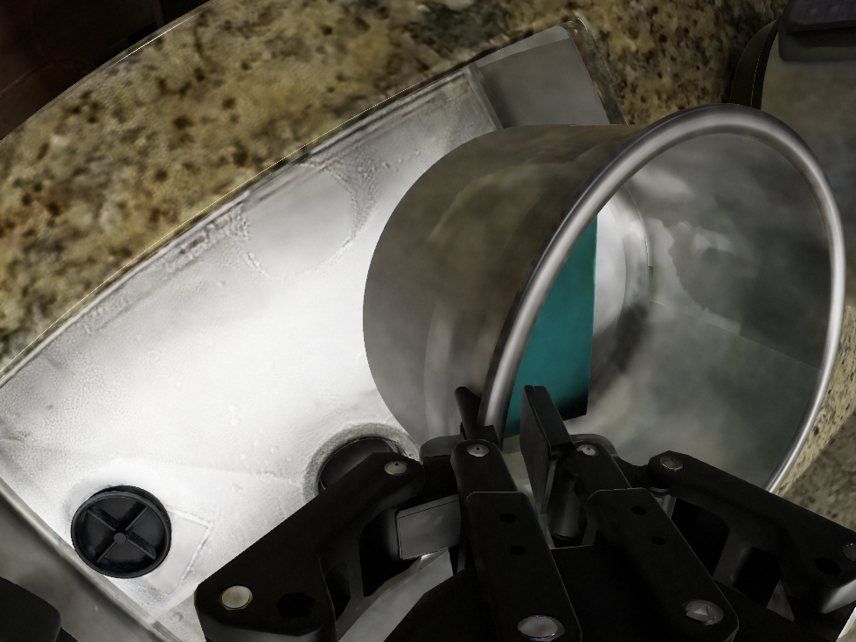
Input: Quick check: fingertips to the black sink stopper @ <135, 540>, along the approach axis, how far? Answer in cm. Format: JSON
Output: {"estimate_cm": 18.6}
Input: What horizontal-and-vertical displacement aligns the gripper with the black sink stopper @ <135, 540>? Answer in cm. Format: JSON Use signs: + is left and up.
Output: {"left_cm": 24.8, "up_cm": -20.9}
